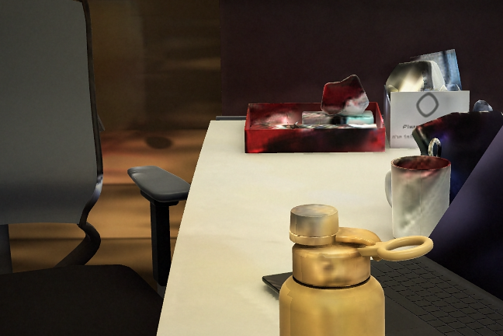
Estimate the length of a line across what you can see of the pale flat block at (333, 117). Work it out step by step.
Actual size: about 13.7 cm
Edges: (302, 118), (373, 117)
Apparent size = sqrt((373 - 302)^2 + (118 - 117)^2) = 71 px
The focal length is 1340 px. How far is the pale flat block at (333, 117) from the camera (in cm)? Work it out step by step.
Depth = focal length * actual size / apparent size = 1340 * 13.7 / 71 = 258.6 cm
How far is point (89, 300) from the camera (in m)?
2.44
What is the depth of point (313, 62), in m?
2.70
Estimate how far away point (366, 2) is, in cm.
267.0
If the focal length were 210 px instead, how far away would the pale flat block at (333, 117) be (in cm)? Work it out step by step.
Depth = focal length * actual size / apparent size = 210 * 13.7 / 71 = 40.5 cm
